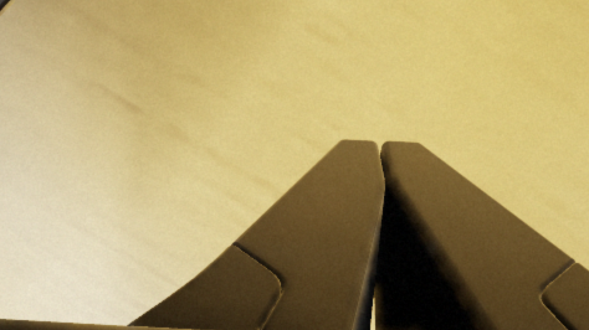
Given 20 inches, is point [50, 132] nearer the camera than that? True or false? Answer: true
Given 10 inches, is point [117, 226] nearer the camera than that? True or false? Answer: true
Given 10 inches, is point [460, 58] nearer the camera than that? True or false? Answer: true
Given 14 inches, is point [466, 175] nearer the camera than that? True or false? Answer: true
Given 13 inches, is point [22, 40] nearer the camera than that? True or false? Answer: true
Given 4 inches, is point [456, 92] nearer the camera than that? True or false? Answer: false
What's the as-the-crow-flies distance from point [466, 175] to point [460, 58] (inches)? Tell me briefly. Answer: Approximately 0.9 inches.
